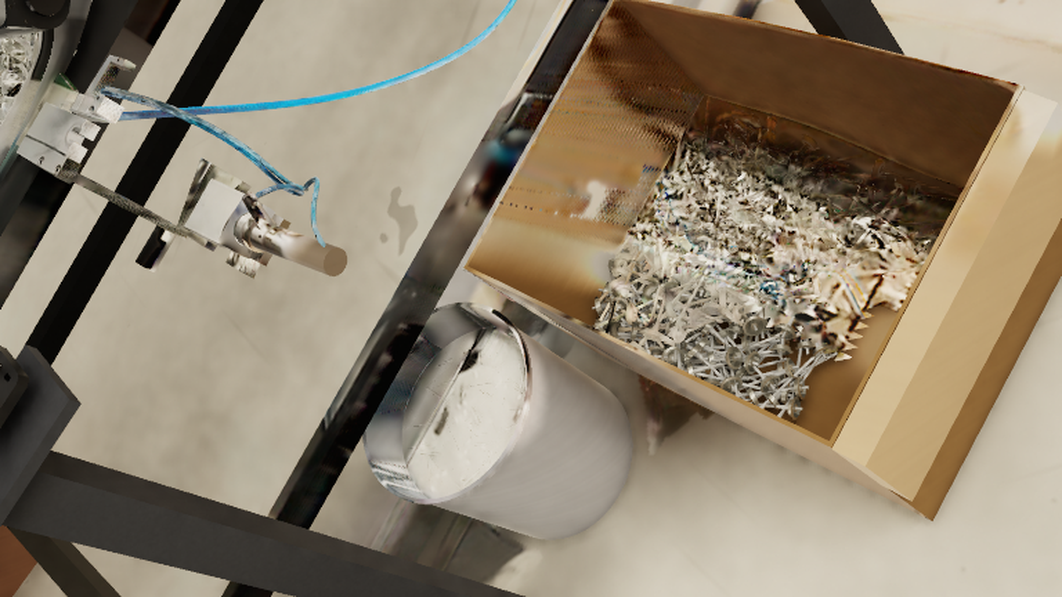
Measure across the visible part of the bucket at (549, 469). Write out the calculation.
Physical size ≈ 24.7 cm
Edges: (463, 514), (554, 352)
Size in the image = √((554 - 463)² + (514 - 352)²) = 186 px
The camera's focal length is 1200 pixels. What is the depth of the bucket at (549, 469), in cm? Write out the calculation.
Depth = focal length × physical size / size in the image = 1200 × 24.7 / 186 = 159.4 cm
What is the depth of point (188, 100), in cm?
206.8
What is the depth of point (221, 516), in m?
1.216
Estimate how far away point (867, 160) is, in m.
1.636
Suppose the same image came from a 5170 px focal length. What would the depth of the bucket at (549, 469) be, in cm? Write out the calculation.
Depth = focal length × physical size / size in the image = 5170 × 24.7 / 186 = 686.6 cm
